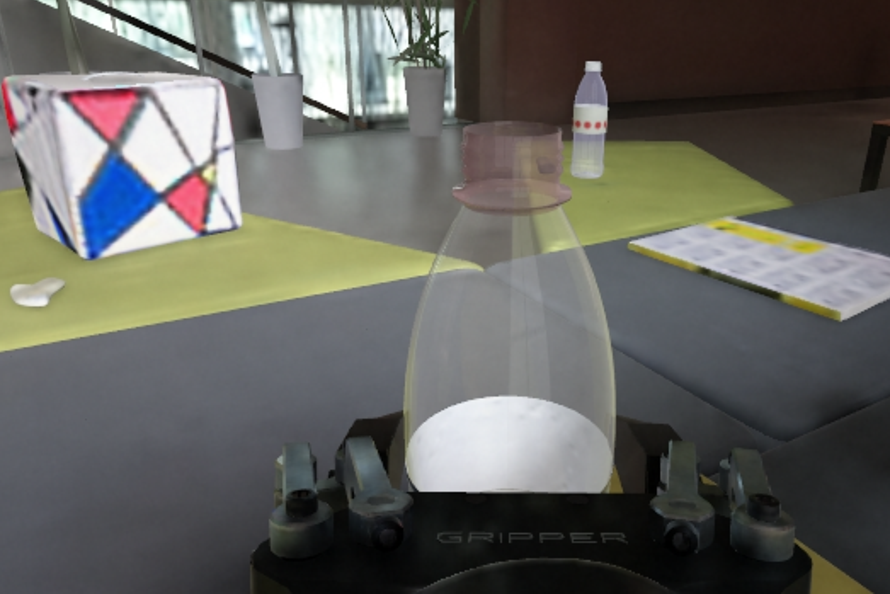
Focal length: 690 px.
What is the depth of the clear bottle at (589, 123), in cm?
128.3
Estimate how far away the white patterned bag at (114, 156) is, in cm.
88.6
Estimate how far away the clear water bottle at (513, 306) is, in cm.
19.0
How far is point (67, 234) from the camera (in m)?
0.867
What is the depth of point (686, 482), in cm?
13.0
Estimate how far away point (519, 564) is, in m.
0.087
